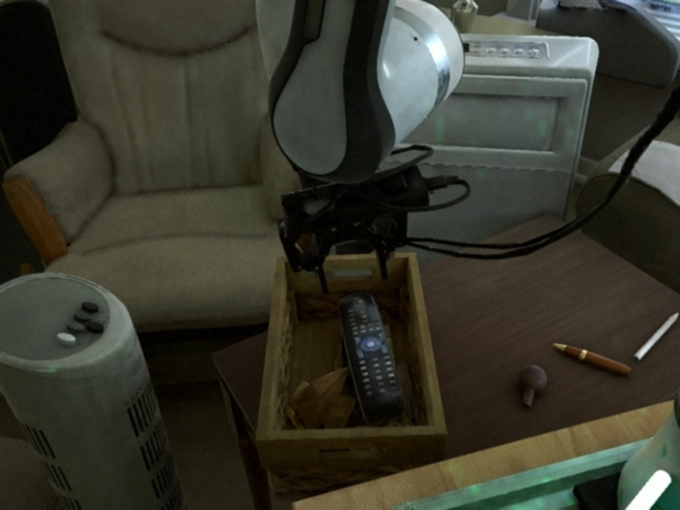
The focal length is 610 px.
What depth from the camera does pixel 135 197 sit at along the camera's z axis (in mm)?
1512

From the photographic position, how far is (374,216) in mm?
551

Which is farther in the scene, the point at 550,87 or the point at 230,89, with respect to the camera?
the point at 230,89

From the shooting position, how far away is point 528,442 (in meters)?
0.569

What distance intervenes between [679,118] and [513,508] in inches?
37.61

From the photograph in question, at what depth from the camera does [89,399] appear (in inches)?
27.56

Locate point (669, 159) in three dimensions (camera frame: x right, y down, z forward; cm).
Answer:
(54.3, -15.7, 101.1)

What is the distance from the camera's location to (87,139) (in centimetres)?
142.0

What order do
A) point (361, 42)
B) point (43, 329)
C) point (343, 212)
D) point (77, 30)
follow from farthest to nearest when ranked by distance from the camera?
point (77, 30), point (43, 329), point (343, 212), point (361, 42)

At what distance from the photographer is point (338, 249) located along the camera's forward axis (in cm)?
126.7

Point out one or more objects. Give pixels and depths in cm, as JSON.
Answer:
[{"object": "large black remote control", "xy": [360, 330], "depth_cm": 78.8}, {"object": "white pen", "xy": [637, 357], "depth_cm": 83.9}, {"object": "golden-brown angular ornament", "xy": [315, 409], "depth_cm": 72.1}, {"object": "wooden pen", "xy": [597, 360], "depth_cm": 83.3}, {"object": "sphere-shaped toy", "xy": [533, 374], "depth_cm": 78.8}]

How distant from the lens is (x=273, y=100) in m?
0.435

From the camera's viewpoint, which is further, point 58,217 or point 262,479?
point 58,217

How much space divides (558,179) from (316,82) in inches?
31.93

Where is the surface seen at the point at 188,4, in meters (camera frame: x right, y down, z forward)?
(-0.351, -0.579, 1.419)

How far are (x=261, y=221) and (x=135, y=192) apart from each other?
1.299 feet

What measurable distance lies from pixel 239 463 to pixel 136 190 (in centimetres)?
70.5

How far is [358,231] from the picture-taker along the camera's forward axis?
51.8cm
